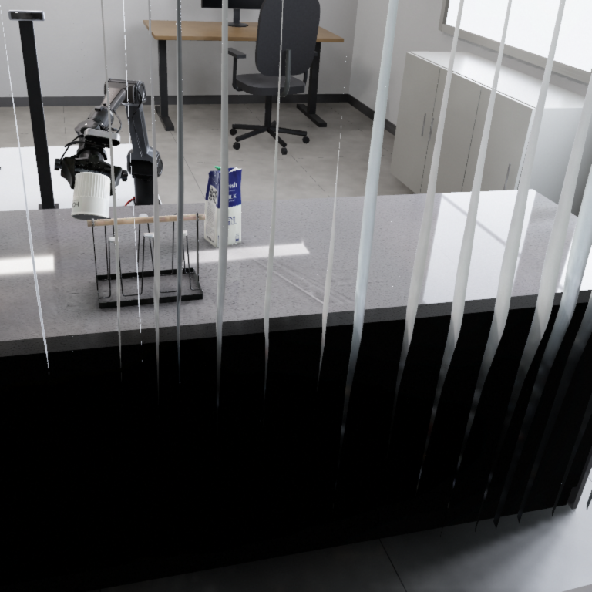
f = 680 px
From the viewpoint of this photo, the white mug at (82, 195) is 1.5 metres away.
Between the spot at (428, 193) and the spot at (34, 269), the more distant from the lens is the spot at (428, 193).
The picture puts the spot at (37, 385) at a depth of 1.5 metres.
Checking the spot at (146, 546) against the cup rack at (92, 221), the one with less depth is the cup rack at (92, 221).
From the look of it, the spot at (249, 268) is 1.7 metres from the camera.
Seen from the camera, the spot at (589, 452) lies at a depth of 2.1 metres.
